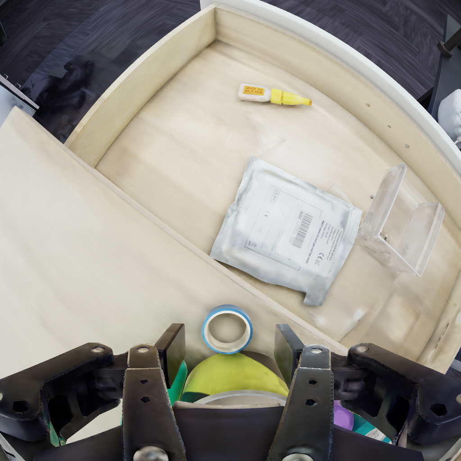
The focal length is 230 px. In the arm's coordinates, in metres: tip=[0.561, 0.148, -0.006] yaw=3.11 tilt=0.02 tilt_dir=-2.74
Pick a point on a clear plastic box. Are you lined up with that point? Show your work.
Clear plastic box: at (416, 218)
Going straight down, the gripper lands at: (229, 320)
Gap right in the image: about 0.315 m
Gap up in the image: about 0.094 m
Image right, in the arm's axes = (cos(yaw), sin(yaw)) = (cos(3.11), sin(3.11)) = (-1.000, 0.032)
Image up, in the arm's axes = (-sin(yaw), cos(yaw)) = (-0.032, -1.000)
Move = gap right * image right + gap up * image up = 0.315 * (-1.000, 0.032) + 0.094 * (-0.032, -1.000) = (-0.318, -0.084) m
Target = tip + move = (0.561, 0.148) + (-0.318, -0.084) = (0.243, 0.064) m
Length of the move = sqrt((-0.318)^2 + (-0.084)^2) = 0.329 m
Lined up (within 0.02 m)? 0.329 >= 0.02, so no
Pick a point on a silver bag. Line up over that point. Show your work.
Silver bag: at (306, 232)
Going straight down, the gripper lands at: (229, 320)
Gap right in the image: about 0.107 m
Gap up in the image: about 0.070 m
Image right, in the arm's axes = (cos(yaw), sin(yaw)) = (cos(3.11), sin(3.11)) = (-1.000, 0.032)
Image up, in the arm's axes = (-sin(yaw), cos(yaw)) = (-0.032, -1.000)
Move = gap right * image right + gap up * image up = 0.107 * (-1.000, 0.032) + 0.070 * (-0.032, -1.000) = (-0.109, -0.067) m
Target = tip + move = (0.561, 0.148) + (-0.109, -0.067) = (0.452, 0.081) m
Length of the move = sqrt((-0.109)^2 + (-0.067)^2) = 0.128 m
Already lined up (within 0.02 m)? 0.128 >= 0.02, so no
